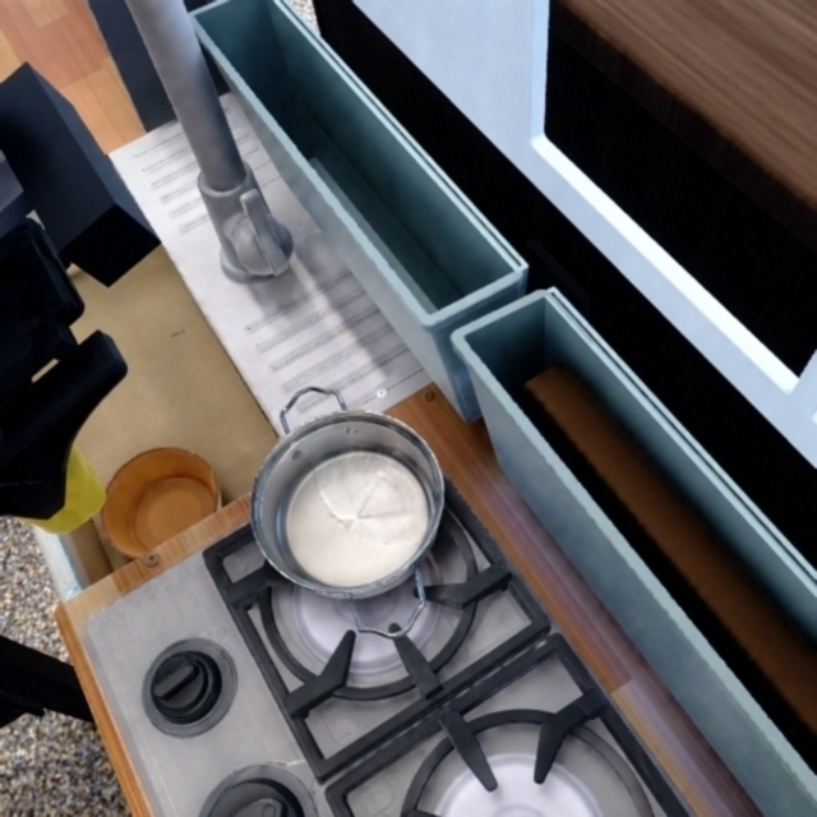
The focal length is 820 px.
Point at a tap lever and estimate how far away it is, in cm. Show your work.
Location: (268, 254)
Edge pixels: (237, 253), (278, 221)
Span in the image = √((278 - 237)² + (253 - 221)²) = 52 px
True span ≈ 3.2 cm
Distance = focal length × true span / span in the image = 820 × 3.2 / 52 = 50.5 cm
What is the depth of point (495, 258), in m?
0.35
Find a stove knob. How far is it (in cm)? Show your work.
Location: (184, 700)
Edge pixels: (186, 651), (186, 724)
Span in the image = 724 - 651 = 73 px
True span ≈ 3.5 cm
Distance = focal length × true span / span in the image = 820 × 3.5 / 73 = 39.3 cm
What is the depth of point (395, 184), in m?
0.42
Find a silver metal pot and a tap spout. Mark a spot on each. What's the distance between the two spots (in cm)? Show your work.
Silver metal pot: pixel (307, 517), depth ≈ 43.9 cm
Tap spout: pixel (167, 44), depth ≈ 41.0 cm
Gap in the image plane ≈ 24.9 cm
Depth gap = 43.9 - 41.0 = 2.9 cm
Distance = √(gap in the image plane² + depth gap²) = √(24.9² + 2.9²) = 25.1 cm
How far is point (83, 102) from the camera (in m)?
0.67
